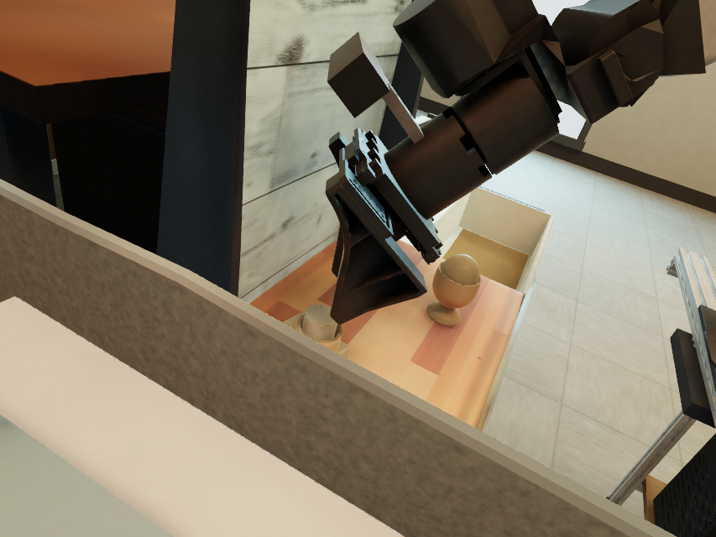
**Question:** I want the one farther from the camera, the beige ball at (467, 272) or pixel (138, 313).
[A] pixel (138, 313)
[B] the beige ball at (467, 272)
**Answer:** [B] the beige ball at (467, 272)

**Question:** what depth is pixel (634, 414) at
[A] 129.6 cm
[B] 251.8 cm
**Answer:** [A] 129.6 cm

**Question:** Depth to the footed cup at (446, 310), please.
[A] 99.0 cm
[B] 187.1 cm
[C] 52.4 cm
[D] 353.7 cm
**Answer:** [C] 52.4 cm

**Question:** Depth estimate for pixel (467, 211), please.
[A] 173.3 cm
[B] 96.4 cm
**Answer:** [B] 96.4 cm

**Question:** What's the z-distance of pixel (306, 375) from the camera?
[A] 10.3 cm
[B] 27.1 cm
[C] 16.7 cm
**Answer:** [C] 16.7 cm

**Question:** How far does the camera sit from pixel (368, 278)?
[A] 17.0 cm
[B] 68.8 cm
[C] 34.2 cm
[D] 138.4 cm
**Answer:** [C] 34.2 cm

